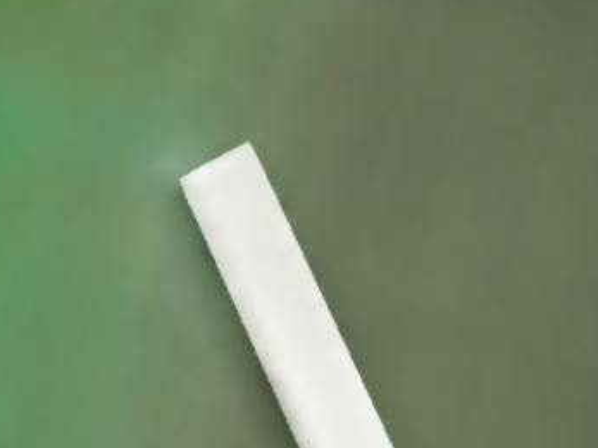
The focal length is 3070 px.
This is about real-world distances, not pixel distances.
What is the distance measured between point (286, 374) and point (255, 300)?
23mm

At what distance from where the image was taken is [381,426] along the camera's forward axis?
0.72m

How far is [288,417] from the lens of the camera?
71.5 centimetres

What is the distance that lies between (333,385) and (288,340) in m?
0.02

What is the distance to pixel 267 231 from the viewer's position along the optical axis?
0.75 m

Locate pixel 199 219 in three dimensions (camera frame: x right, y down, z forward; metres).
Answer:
(-0.024, -0.001, 0.750)

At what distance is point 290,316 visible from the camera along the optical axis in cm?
73.4

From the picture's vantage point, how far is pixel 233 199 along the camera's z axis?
0.76 metres

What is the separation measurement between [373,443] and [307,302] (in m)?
0.04

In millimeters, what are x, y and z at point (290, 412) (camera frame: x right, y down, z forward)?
(-2, 44, 716)

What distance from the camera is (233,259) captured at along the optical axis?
74.3 cm

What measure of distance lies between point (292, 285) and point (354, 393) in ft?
0.11

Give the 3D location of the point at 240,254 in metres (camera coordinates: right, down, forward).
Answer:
(-0.014, 0.007, 0.745)

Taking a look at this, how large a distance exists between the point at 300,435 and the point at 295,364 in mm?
20

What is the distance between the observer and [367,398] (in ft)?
2.36

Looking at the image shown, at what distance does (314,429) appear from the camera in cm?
71.4

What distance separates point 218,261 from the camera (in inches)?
29.24
